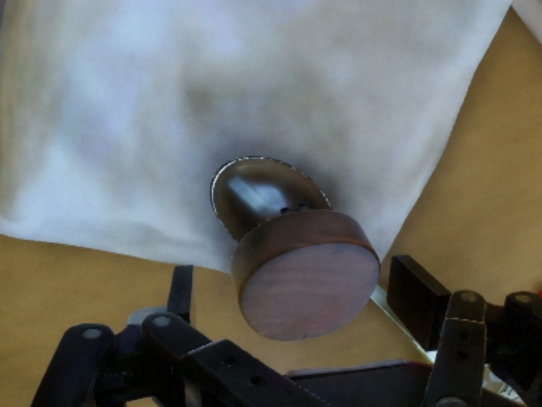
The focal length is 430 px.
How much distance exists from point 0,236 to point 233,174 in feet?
0.357

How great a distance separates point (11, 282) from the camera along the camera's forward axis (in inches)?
6.87

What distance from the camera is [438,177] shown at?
0.571 feet

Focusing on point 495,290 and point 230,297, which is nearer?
point 230,297

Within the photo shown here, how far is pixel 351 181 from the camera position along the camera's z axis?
164mm

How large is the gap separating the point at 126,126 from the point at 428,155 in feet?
0.369

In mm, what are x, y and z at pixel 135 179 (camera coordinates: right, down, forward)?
(-50, -9, 153)

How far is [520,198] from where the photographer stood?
7.34 inches

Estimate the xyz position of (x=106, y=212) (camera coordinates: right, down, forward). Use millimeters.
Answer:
(-63, 4, 156)

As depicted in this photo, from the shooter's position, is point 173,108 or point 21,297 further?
point 21,297

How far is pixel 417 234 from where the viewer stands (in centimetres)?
18.8

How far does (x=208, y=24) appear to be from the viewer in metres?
0.129

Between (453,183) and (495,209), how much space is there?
0.032 m

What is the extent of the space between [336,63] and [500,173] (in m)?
0.096

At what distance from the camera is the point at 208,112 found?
0.144 m

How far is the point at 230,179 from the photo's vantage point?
0.482 ft

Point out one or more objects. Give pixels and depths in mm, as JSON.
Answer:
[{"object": "brown disc", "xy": [289, 287], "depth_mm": 153}, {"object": "spoon", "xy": [240, 202], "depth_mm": 157}]

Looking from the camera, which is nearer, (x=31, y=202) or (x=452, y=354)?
(x=452, y=354)
